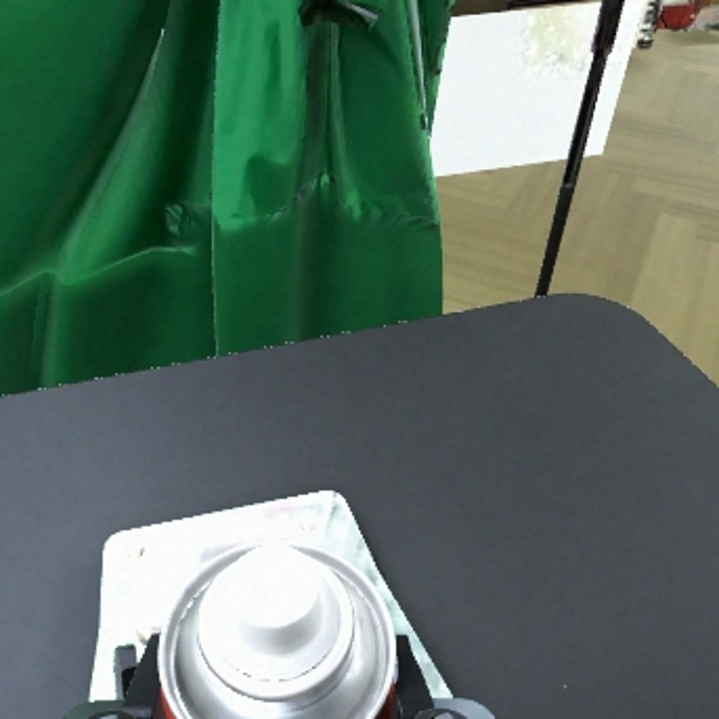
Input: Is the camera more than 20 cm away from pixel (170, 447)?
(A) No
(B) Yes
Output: B
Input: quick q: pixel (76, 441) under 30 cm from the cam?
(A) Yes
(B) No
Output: B
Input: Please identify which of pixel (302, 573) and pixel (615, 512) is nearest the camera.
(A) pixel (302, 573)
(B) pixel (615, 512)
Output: A
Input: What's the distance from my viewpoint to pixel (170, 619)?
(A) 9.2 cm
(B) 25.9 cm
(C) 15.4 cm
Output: C
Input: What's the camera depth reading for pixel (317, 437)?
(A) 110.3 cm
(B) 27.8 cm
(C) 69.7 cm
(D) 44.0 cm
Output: D
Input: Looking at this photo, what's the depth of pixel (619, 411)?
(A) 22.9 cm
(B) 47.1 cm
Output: B
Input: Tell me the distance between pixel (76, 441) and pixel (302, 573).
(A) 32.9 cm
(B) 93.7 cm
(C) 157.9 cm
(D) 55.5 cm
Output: A
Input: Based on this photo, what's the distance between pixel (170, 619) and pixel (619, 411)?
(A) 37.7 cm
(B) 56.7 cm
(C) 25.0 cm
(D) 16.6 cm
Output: A
